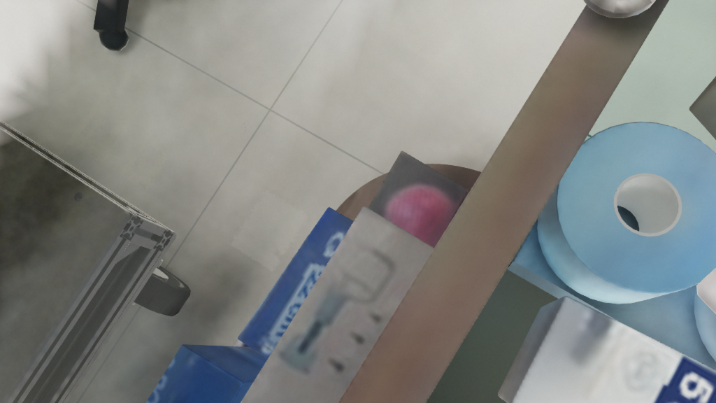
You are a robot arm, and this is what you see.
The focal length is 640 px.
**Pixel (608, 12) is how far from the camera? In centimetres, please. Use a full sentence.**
From where the picture was taken, pixel (608, 12) is about 12.5 centimetres away.

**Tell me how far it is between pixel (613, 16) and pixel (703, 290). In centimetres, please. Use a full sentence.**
The vector from pixel (613, 16) to pixel (703, 290) has a length of 5.4 centimetres.

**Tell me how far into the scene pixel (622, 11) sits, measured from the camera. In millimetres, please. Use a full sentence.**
In camera coordinates, pixel (622, 11) has a depth of 124 millimetres.

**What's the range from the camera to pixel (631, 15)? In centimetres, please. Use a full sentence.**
From the viewpoint of this photo, pixel (631, 15) is 12.5 centimetres away.

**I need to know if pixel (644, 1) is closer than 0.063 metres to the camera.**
no

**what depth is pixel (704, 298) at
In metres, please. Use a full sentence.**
Pixel (704, 298) has a depth from the camera of 0.111 metres.

